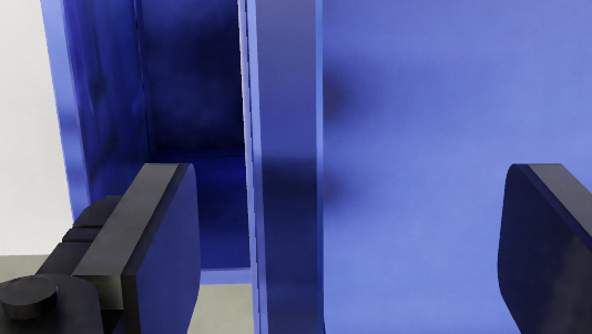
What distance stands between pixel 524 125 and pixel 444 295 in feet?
0.270

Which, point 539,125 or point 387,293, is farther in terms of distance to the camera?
point 387,293

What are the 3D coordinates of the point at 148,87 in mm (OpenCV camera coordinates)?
(-106, -57, 520)

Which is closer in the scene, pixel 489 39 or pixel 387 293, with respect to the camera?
pixel 489 39

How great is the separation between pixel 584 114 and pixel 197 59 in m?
0.301

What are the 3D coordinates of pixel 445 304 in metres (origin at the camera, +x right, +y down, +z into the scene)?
(0.066, 0.060, 0.316)

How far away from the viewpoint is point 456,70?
0.277 metres

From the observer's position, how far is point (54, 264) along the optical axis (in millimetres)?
84

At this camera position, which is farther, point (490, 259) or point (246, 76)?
point (490, 259)

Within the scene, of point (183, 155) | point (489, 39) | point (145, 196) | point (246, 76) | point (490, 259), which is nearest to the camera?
point (145, 196)

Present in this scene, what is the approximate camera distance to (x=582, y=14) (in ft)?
0.887

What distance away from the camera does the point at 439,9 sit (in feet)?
0.880

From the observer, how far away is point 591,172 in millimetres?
294

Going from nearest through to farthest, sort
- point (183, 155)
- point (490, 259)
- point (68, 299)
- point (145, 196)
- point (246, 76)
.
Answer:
point (68, 299), point (145, 196), point (246, 76), point (490, 259), point (183, 155)

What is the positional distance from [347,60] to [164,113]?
281mm

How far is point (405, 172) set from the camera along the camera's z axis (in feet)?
0.959

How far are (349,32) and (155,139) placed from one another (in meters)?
0.296

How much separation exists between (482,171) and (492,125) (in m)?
0.020

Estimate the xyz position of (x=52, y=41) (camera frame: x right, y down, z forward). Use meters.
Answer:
(-0.115, -0.059, 0.341)

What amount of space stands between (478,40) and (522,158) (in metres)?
0.053

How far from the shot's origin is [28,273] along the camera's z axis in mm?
1446

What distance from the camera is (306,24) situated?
0.103 m

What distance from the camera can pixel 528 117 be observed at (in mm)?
285
